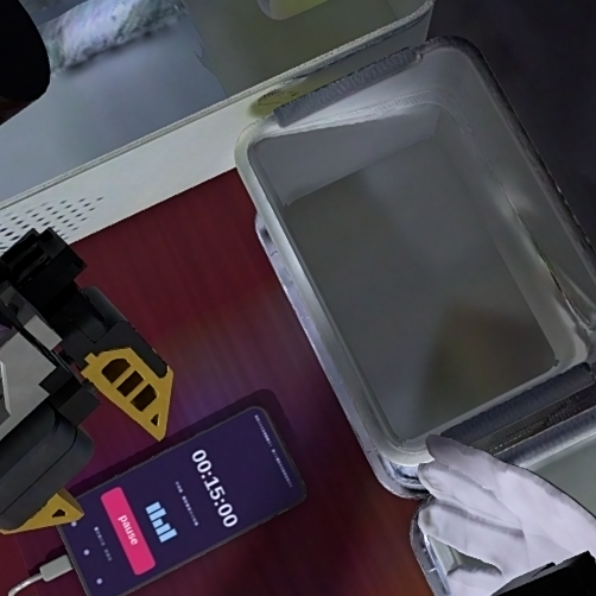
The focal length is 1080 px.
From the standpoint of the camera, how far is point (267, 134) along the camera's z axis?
2.197ft

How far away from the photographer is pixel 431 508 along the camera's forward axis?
23.59 inches

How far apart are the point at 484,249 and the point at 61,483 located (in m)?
0.465

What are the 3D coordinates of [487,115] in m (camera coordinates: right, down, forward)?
(0.120, -0.115, 0.678)

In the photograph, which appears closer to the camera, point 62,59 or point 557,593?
point 557,593

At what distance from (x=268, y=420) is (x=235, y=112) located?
21.3 cm

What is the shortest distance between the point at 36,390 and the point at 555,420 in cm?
47.7

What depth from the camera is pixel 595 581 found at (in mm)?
298

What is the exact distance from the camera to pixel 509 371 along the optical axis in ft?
2.450

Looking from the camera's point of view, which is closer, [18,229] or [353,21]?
[18,229]

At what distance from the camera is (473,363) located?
74.9 cm

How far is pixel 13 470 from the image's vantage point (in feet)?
1.139

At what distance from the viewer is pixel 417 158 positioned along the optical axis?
78.2 centimetres

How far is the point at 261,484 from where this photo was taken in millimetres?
740

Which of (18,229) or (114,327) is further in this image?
(18,229)

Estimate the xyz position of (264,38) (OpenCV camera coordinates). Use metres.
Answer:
(-0.026, -0.196, 0.813)

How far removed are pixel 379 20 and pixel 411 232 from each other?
0.169m
